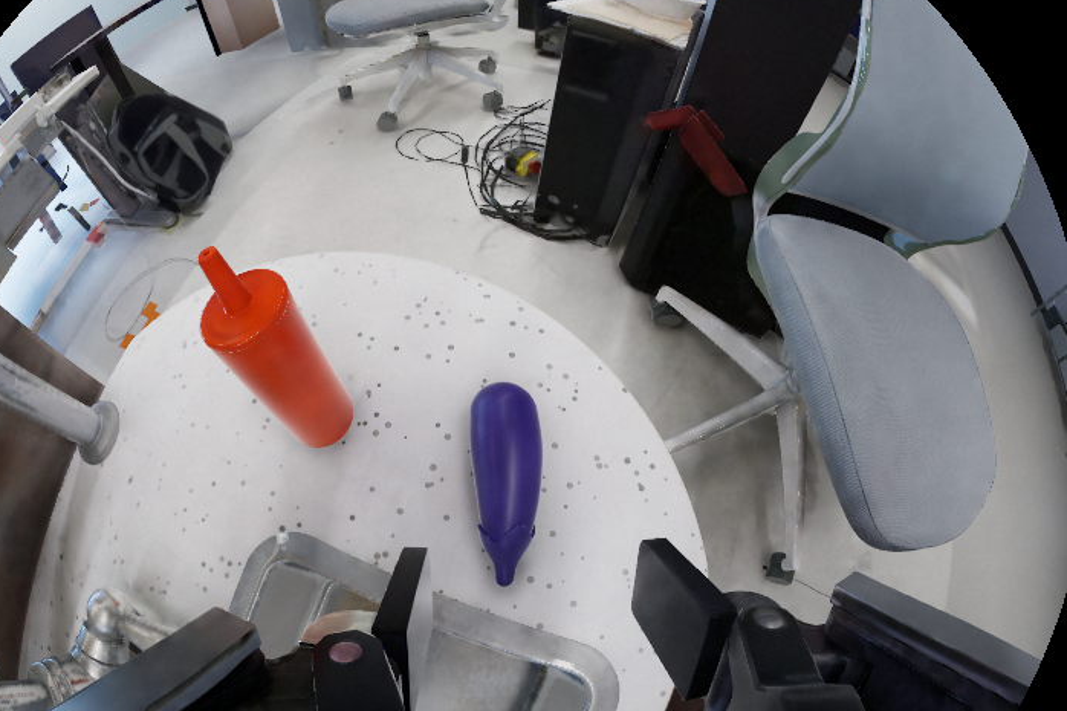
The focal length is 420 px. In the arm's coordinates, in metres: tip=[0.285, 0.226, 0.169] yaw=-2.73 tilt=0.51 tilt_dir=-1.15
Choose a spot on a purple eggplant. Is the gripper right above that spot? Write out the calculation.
Purple eggplant: at (511, 445)
Going straight down, the gripper lands at: (514, 568)
Gap right in the image: about -0.002 m
Gap up in the image: about 0.048 m
Image right, in the arm's axes = (cos(yaw), sin(yaw)) = (cos(-2.73), sin(-2.73)) = (-0.916, -0.400)
Image up, in the arm's axes = (-sin(yaw), cos(yaw)) = (0.400, -0.916)
Move = gap right * image right + gap up * image up = -0.002 * (-0.916, -0.400) + 0.048 * (0.400, -0.916) = (0.021, -0.043) m
New position = tip + move = (0.285, 0.226) + (0.021, -0.043) = (0.306, 0.183) m
Distance to move = sqrt(0.021^2 + (-0.043)^2) = 0.048 m
Lined up (within 0.02 m)? 0.048 >= 0.02, so no
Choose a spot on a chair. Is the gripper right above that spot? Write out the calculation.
Chair: at (864, 412)
Going straight down, the gripper lands at: (514, 568)
Gap right in the image: about 0.386 m
Gap up in the image: about 0.115 m
Image right, in the arm's axes = (cos(yaw), sin(yaw)) = (cos(-2.73), sin(-2.73)) = (-0.916, -0.400)
Image up, in the arm's axes = (-sin(yaw), cos(yaw)) = (0.400, -0.916)
Move = gap right * image right + gap up * image up = 0.386 * (-0.916, -0.400) + 0.115 * (0.400, -0.916) = (-0.308, -0.260) m
New position = tip + move = (0.285, 0.226) + (-0.308, -0.260) = (-0.023, -0.034) m
Distance to move = sqrt((-0.308)^2 + (-0.260)^2) = 0.403 m
Lined up (within 0.02 m)? 0.403 >= 0.02, so no
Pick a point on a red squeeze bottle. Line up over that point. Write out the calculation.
Red squeeze bottle: at (311, 387)
Going straight down, the gripper lands at: (514, 568)
Gap right in the image: about -0.080 m
Gap up in the image: about 0.065 m
Image right, in the arm's axes = (cos(yaw), sin(yaw)) = (cos(-2.73), sin(-2.73)) = (-0.916, -0.400)
Image up, in the arm's axes = (-sin(yaw), cos(yaw)) = (0.400, -0.916)
Move = gap right * image right + gap up * image up = -0.080 * (-0.916, -0.400) + 0.065 * (0.400, -0.916) = (0.099, -0.028) m
New position = tip + move = (0.285, 0.226) + (0.099, -0.028) = (0.384, 0.198) m
Distance to move = sqrt(0.099^2 + (-0.028)^2) = 0.103 m
Already lined up (within 0.02 m)? 0.103 >= 0.02, so no
